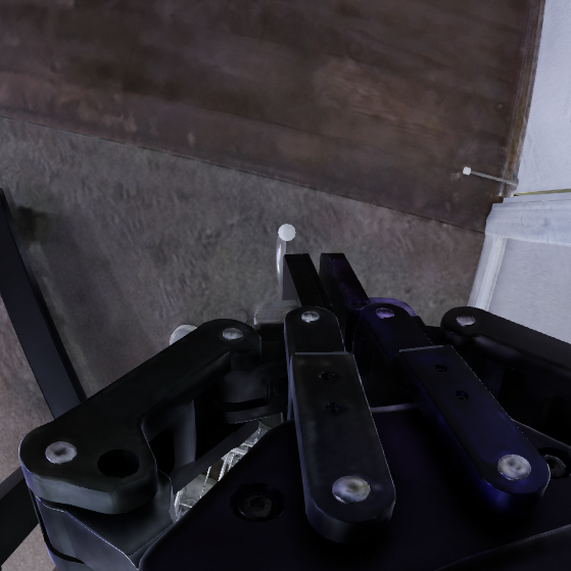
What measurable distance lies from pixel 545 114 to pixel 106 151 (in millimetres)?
781

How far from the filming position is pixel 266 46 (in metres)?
0.957

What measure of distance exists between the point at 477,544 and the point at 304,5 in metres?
1.032

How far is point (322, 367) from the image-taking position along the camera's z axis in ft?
0.332

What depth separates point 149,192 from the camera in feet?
3.251

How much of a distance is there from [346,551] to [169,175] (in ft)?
3.181

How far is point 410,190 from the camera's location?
3.231 feet

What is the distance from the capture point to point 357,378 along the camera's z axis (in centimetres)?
9.8

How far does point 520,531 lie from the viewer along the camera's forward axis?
0.073 metres

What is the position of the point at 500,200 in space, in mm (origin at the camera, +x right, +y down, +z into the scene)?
(399, -150, 982)

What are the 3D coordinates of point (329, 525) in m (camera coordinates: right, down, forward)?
(0.006, 0.032, 0.070)

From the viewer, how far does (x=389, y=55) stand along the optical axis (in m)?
0.953

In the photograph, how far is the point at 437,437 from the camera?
90 millimetres

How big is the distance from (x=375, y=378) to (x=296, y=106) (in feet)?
3.005

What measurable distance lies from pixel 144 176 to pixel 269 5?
1.297 feet

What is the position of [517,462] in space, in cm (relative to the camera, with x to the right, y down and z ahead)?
(3.5, 2.7, 7.7)

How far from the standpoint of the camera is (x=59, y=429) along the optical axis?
0.284 ft
